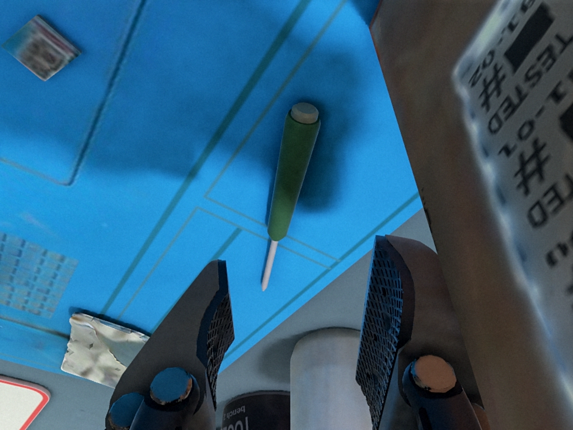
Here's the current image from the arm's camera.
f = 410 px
From this vantage point, how far off is the point at [355, 132]?
Answer: 15.2 centimeters
Pick the nearer of the green screwdriver at pixel [297, 119] and the point at [462, 391].
Answer: the point at [462, 391]
How far from the camera would you say the tiny rectangular component at pixel [40, 47] is?
Answer: 12.9 centimeters
Depth reading at the point at [320, 174]?
Answer: 16.5 centimeters
What depth does the camera see the point at [231, 195] at?
Answer: 17.3 centimeters
how far away is the point at [311, 93] from the camera in this shot
Answer: 14.1 centimeters
whether the point at [67, 96] is farther from the viewer than the point at [315, 391]
True or false?
Answer: false
